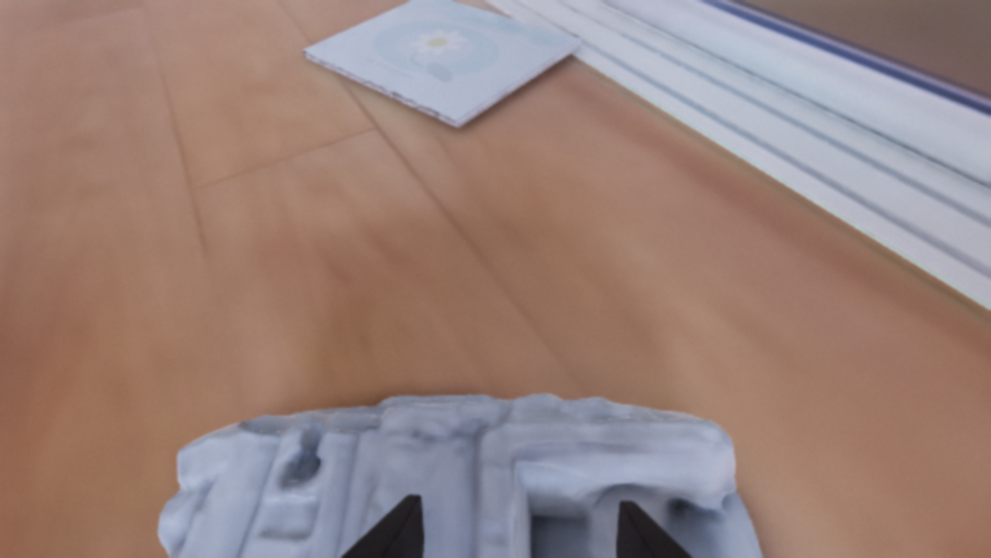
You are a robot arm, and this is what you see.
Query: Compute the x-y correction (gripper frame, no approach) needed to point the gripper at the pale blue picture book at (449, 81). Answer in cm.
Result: 6.6 centimetres left, then 13.4 centimetres up
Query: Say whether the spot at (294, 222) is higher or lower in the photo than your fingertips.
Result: Higher
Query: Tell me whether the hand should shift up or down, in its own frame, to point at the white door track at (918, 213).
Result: Up
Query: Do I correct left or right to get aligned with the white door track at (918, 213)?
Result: Right
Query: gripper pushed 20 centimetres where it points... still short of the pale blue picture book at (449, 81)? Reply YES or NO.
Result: YES
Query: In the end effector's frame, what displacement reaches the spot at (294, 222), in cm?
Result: 15.8 centimetres left, then 2.5 centimetres up, then 23.5 centimetres forward
